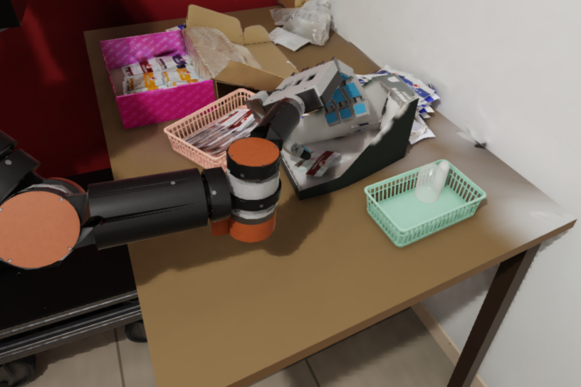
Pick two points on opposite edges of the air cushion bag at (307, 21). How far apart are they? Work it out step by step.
Actual size ≈ 13.3 cm
Opposite edges: (292, 14), (328, 32)
Size in pixels = √((328 - 292)² + (32 - 14)²) = 40 px
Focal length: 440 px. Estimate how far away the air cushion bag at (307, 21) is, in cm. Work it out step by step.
Depth = focal length × actual size / size in pixels = 440 × 13.3 / 40 = 146.3 cm
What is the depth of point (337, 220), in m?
0.80
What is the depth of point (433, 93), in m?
1.09
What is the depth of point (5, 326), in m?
1.01
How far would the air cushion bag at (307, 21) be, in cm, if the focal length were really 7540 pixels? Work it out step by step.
Depth = focal length × actual size / size in pixels = 7540 × 13.3 / 40 = 2507.1 cm
